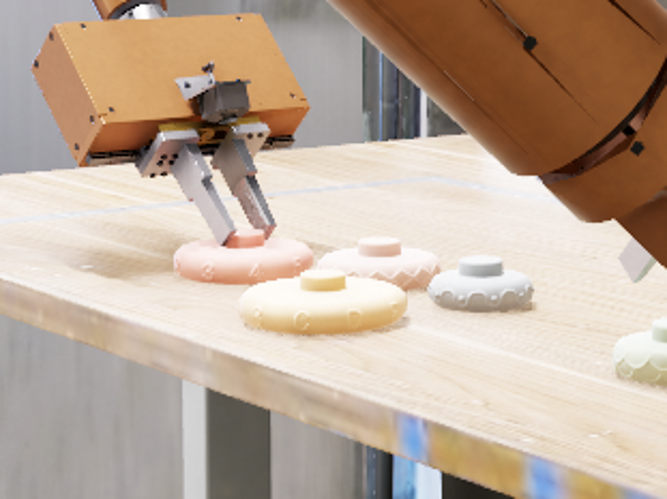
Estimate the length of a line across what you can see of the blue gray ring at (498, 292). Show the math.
Real size ≈ 5.9 cm
Edge pixels: (431, 283), (531, 283)
Apparent size = 531 - 431 = 100 px
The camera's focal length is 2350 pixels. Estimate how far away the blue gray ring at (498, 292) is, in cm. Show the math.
Distance = focal length × real size / apparent size = 2350 × 5.9 / 100 = 138.7 cm
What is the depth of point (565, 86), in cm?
65.3
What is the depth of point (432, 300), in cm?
139.0
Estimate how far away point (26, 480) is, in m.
3.243
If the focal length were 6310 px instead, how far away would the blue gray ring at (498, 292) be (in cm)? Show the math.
Distance = focal length × real size / apparent size = 6310 × 5.9 / 100 = 372.3 cm
